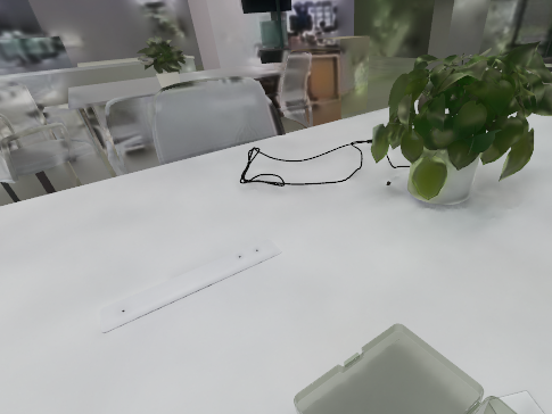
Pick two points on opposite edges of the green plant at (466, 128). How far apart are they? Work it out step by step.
Physical span ≈ 26.6 cm
Endpoints: (458, 54), (473, 184)
Span in the image = √((473 - 458)² + (184 - 54)²) = 131 px
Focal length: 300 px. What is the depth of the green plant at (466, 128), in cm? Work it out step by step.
Depth = focal length × physical span / span in the image = 300 × 26.6 / 131 = 60.9 cm
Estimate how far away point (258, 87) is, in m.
1.102
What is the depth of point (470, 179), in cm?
63.6
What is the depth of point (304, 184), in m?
0.763
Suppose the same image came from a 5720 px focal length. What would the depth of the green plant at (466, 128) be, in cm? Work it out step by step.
Depth = focal length × physical span / span in the image = 5720 × 26.6 / 131 = 1161.5 cm
